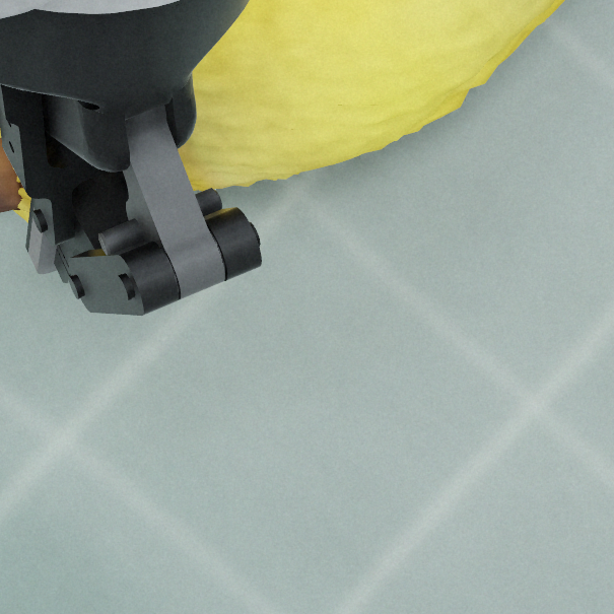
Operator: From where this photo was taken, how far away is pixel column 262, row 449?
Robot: approx. 0.537 metres
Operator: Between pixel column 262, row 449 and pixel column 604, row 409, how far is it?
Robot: approx. 0.086 metres
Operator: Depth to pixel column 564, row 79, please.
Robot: approx. 0.566 metres
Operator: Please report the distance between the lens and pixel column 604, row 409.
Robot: approx. 0.544 metres
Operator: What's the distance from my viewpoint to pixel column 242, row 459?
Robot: approx. 0.537 metres
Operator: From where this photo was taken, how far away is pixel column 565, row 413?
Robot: approx. 0.543 metres
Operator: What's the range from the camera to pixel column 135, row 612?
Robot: approx. 0.535 metres
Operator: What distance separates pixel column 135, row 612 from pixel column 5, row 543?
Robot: approx. 0.036 metres
